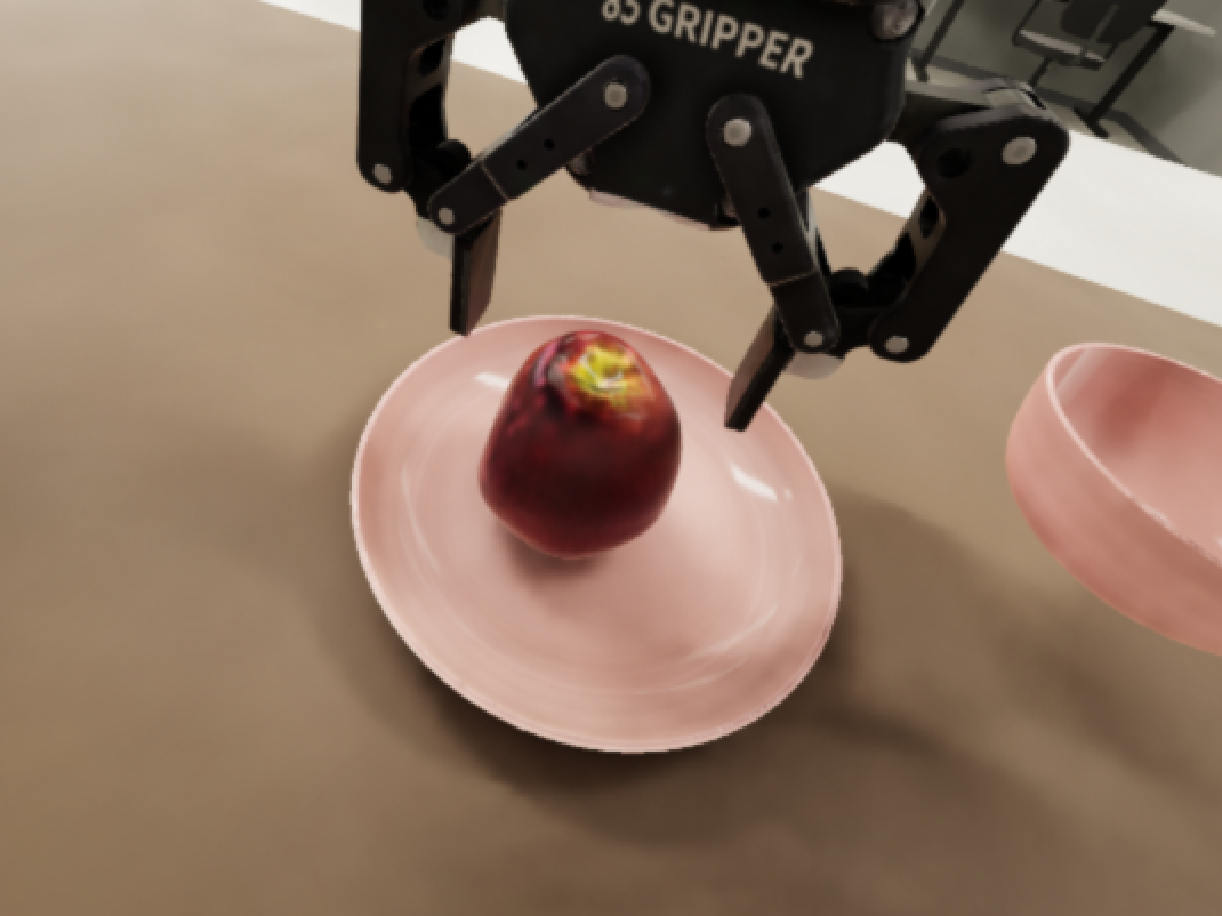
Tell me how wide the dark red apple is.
6.7 cm.
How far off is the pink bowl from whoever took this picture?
23.6 cm.
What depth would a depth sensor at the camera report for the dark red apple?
18.3 cm.
